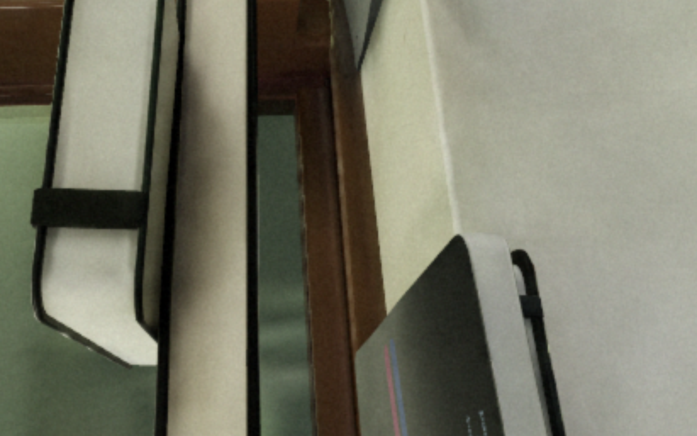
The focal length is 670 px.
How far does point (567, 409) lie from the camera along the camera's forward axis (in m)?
0.264

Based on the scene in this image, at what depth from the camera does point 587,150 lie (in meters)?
0.306

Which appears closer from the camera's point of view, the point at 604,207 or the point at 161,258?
the point at 161,258

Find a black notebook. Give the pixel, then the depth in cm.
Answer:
(105, 58), 10.5 cm

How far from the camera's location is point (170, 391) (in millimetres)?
107

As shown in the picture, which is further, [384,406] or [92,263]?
[384,406]

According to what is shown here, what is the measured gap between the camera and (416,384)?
0.230m

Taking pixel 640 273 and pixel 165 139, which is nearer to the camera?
pixel 165 139

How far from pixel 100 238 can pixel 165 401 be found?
2.9 centimetres

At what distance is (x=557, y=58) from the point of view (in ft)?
1.053

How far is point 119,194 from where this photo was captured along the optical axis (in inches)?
3.80

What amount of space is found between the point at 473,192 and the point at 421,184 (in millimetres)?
44

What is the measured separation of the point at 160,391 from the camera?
106 millimetres

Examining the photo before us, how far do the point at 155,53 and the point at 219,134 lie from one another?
0.082 feet

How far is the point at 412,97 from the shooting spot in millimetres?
342

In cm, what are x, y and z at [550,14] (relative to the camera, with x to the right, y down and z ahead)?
(9.0, -9.3, 32.9)

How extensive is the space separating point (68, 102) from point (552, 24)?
27.2 cm

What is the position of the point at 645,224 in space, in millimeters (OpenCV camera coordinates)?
(118, 3, 296)
